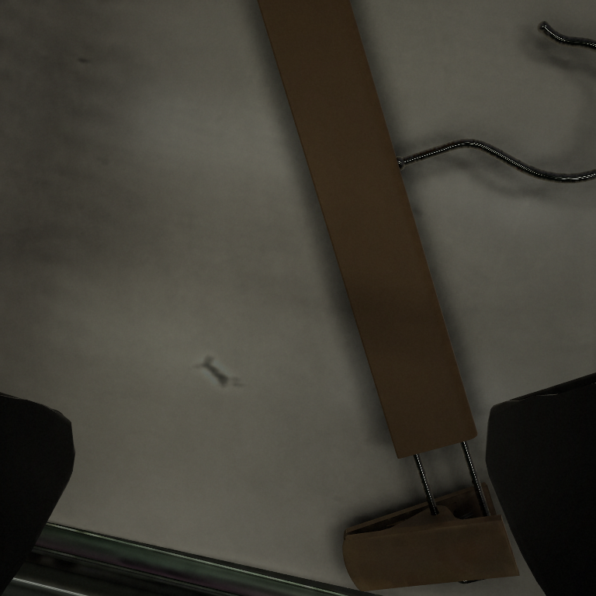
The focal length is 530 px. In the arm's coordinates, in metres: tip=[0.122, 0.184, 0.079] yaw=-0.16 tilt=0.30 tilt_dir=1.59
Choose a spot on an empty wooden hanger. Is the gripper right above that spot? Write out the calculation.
Empty wooden hanger: at (342, 146)
Going straight down, the gripper lands at: (304, 314)
Error right in the picture ~ 0.012 m
Error up in the picture ~ 0.056 m
Picture right, in the arm's axes = (cos(yaw), sin(yaw)) = (cos(-0.16), sin(-0.16)) = (0.987, -0.159)
Picture up, in the arm's axes = (-sin(yaw), cos(yaw)) = (0.159, 0.987)
Move = error right * picture right + error up * picture up = 0.012 * (0.987, -0.159) + 0.056 * (0.159, 0.987) = (0.021, 0.053) m
New position = tip + move = (0.122, 0.184) + (0.021, 0.053) = (0.143, 0.237) m
Distance to move = sqrt(0.021**2 + 0.053**2) = 0.057 m
Lined up (within 0.02 m)? 0.057 >= 0.02, so no
